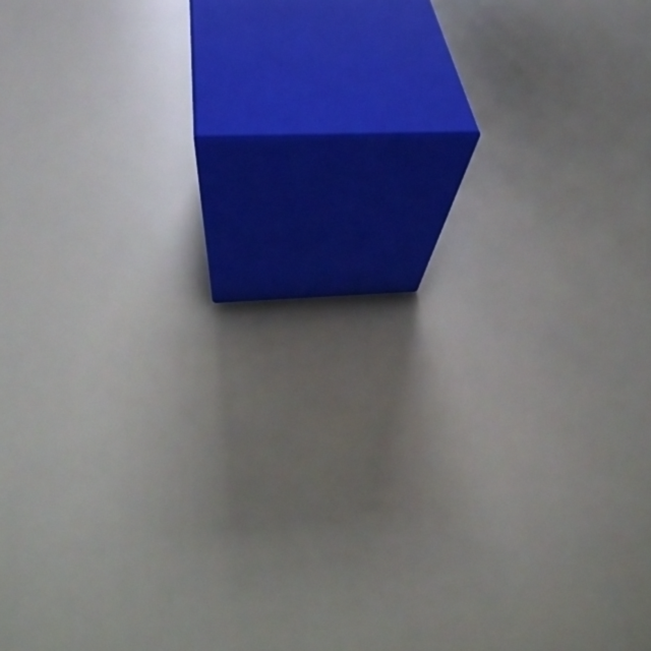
[request] Between the blue cube at x=339, y=103 and the spot at pixel x=610, y=338, what's the distance? Roughly is fine.
[reply] I'd say 0.11m.
[request] how far away is the spot at pixel x=636, y=445 from the spot at pixel x=602, y=85
Roughly is fine.
[reply] ~0.15m
[request] between the blue cube at x=339, y=103 and the spot at pixel x=636, y=445 which is further from camera
[reply] My answer is the spot at pixel x=636, y=445.
[request] Which is at less depth: the spot at pixel x=602, y=85 or the spot at pixel x=198, y=536?
[reply] The spot at pixel x=198, y=536 is the nearer one.
[request] Is distance camera to the spot at pixel x=610, y=338 smaller than 0.39m?
[reply] Yep
[request] At what distance from the camera does the spot at pixel x=14, y=402 appear? Roughly is fine.
[reply] Somewhere near 0.15m.
[request] camera to the spot at pixel x=479, y=491 distance pls
Roughly is fine.
[reply] That's 0.15m.
[request] The spot at pixel x=368, y=472 — depth? Roughly is fine.
[reply] 0.15m from the camera.
